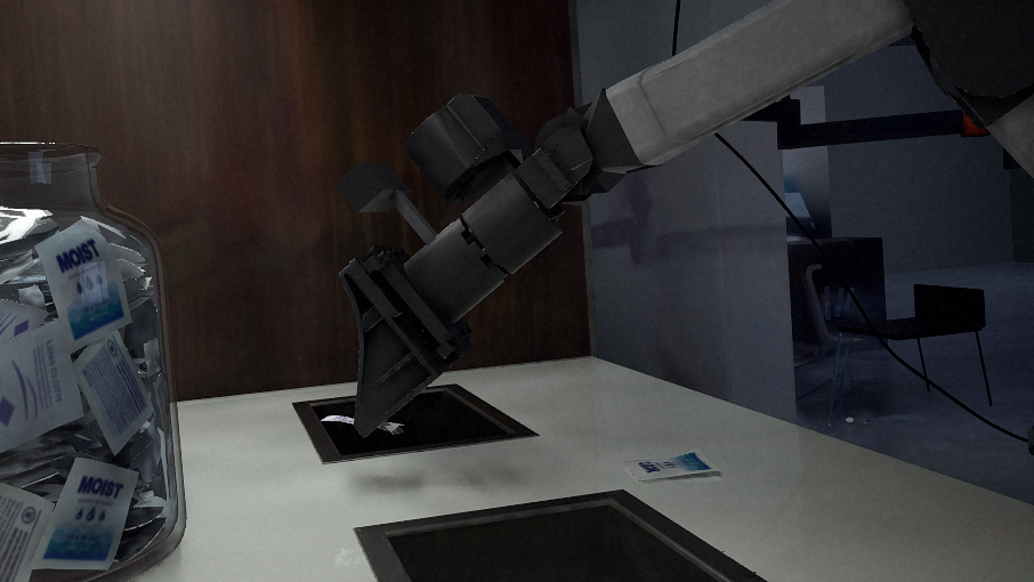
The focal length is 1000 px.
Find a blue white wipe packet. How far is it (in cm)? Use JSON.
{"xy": [675, 466], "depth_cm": 72.5}
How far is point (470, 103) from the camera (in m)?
0.711
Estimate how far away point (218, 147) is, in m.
1.160
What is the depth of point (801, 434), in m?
0.807
